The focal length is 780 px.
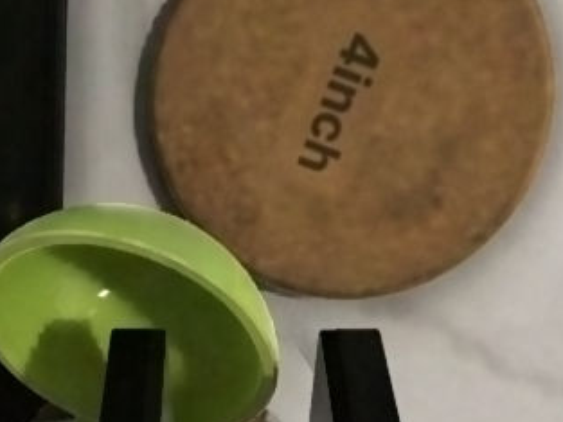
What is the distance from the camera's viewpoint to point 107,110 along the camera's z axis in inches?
8.48

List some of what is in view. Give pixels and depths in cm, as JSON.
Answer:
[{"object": "brown round coaster", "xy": [367, 38], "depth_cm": 19.6}]

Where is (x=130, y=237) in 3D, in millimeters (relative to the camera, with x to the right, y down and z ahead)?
(-17, 3, 88)

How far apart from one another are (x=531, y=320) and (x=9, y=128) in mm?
149

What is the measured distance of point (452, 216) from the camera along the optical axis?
0.652 ft

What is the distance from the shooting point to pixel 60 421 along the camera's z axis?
122mm

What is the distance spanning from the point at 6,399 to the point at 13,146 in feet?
0.24

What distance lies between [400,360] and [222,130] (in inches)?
3.11

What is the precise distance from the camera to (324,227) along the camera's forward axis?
20.2cm

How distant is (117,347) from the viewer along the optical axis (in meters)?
0.09

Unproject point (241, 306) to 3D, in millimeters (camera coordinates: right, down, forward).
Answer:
(-5, 11, 91)

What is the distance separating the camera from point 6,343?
4.23 inches

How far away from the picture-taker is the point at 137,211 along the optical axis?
9.4 centimetres

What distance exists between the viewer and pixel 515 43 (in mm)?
192
